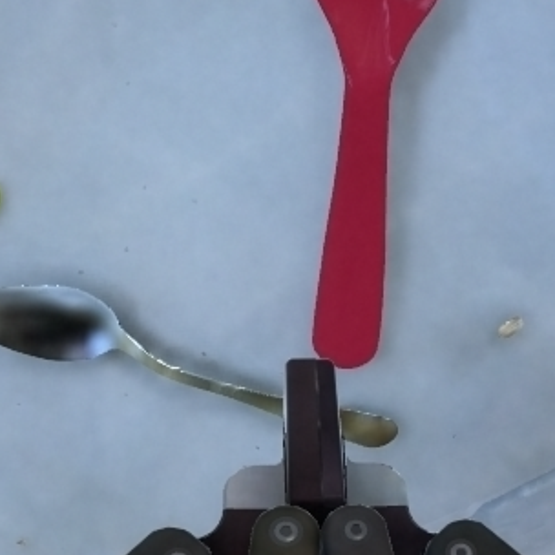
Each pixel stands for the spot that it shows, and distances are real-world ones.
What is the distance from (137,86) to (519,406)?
184 millimetres

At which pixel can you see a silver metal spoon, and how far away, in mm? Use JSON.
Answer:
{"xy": [0, 311], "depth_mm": 174}

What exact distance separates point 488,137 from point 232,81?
7.6 centimetres

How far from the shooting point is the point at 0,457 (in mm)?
242

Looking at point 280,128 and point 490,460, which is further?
point 490,460

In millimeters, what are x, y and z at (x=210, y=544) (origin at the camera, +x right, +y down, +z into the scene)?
(-12, 48, 91)

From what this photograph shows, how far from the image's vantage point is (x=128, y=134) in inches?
6.18

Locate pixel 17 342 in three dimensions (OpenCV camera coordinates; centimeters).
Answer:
(-9.2, 2.2, 18.1)

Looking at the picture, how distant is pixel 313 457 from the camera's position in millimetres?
103

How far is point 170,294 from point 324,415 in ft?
0.295

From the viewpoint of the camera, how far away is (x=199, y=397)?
20.9 cm

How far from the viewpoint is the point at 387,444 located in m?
0.220

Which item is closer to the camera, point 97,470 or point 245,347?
point 245,347

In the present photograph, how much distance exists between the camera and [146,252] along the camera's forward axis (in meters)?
0.177

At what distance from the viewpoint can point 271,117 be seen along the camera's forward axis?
0.503 ft

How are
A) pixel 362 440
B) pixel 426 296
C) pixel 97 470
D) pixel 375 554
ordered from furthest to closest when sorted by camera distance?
pixel 97 470
pixel 362 440
pixel 426 296
pixel 375 554

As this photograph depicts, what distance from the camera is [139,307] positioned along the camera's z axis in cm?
18.8

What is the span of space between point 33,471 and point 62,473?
17 millimetres
